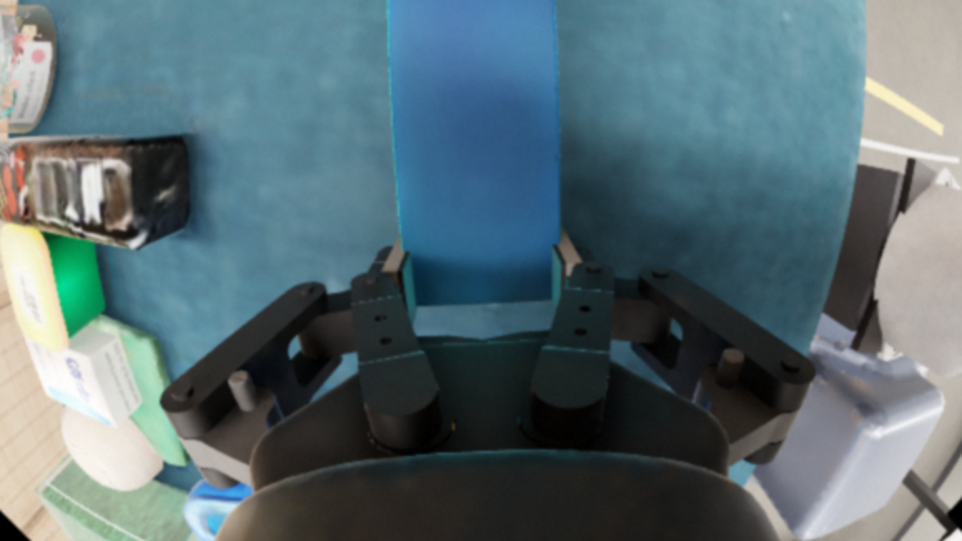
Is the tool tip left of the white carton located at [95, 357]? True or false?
false
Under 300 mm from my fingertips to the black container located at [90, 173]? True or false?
true
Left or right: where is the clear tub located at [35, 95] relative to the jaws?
left
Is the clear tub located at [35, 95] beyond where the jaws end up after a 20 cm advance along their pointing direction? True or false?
false
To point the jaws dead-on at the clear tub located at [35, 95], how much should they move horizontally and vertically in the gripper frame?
13.5 in to the left, 3.9 in up
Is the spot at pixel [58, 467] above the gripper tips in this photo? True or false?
false
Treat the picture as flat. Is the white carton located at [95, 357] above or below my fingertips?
below
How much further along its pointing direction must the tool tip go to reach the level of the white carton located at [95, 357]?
0.8 in
